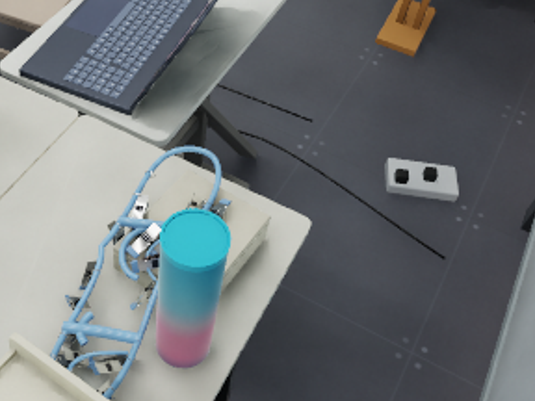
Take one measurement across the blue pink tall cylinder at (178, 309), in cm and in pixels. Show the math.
Actual size ≈ 6.2 cm
Edge pixels: (158, 306), (215, 315)
Size in pixels = √((215 − 158)² + (315 − 306)²) = 58 px
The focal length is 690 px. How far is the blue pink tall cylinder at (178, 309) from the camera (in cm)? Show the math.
Distance from the camera = focal length × actual size ÷ size in pixels = 690 × 6.2 ÷ 58 = 73.8 cm
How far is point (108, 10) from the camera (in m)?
1.313
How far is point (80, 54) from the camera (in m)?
1.232
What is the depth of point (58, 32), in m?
1.264
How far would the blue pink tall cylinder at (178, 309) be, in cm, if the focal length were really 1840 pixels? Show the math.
Distance from the camera = focal length × actual size ÷ size in pixels = 1840 × 6.2 ÷ 58 = 196.7 cm
